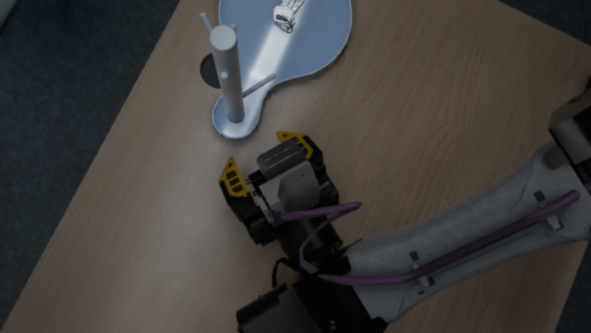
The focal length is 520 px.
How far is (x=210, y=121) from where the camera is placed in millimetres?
650

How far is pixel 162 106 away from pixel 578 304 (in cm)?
113.6

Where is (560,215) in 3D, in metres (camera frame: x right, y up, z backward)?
(0.167, -0.031, -0.329)

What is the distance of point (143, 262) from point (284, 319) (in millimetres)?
223

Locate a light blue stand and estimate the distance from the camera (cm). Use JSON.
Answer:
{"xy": [248, 26], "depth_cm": 65.8}

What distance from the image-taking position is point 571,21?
1374mm

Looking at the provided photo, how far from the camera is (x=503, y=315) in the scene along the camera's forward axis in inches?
25.41

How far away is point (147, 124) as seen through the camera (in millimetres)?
643

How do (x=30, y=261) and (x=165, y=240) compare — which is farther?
(x=30, y=261)

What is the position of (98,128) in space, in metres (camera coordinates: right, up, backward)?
(-0.468, 0.091, -1.244)

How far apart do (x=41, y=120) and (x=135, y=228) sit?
2.481 ft

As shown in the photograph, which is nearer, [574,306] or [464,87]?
[464,87]

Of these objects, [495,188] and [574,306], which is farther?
[574,306]

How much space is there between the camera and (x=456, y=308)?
64.2cm

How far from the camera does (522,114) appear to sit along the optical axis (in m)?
0.682

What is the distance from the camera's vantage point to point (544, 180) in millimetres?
329

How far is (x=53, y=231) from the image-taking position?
3.955 ft

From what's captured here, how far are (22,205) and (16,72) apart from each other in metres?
0.318
